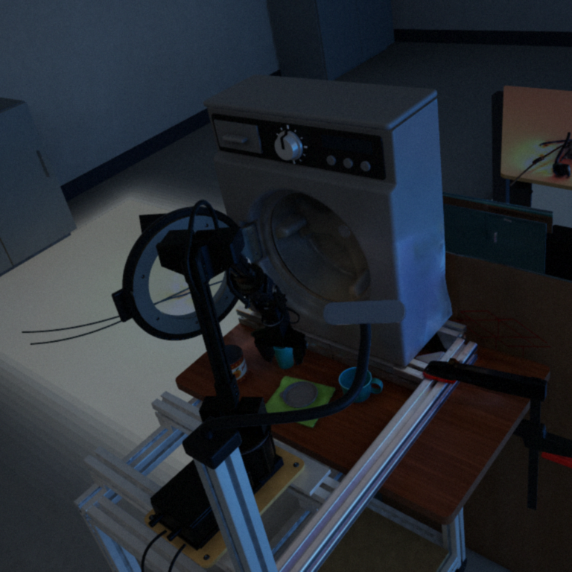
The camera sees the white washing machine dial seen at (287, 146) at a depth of 107 cm.
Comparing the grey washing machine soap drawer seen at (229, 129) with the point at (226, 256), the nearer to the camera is the point at (226, 256).
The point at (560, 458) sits 112 cm from the camera.
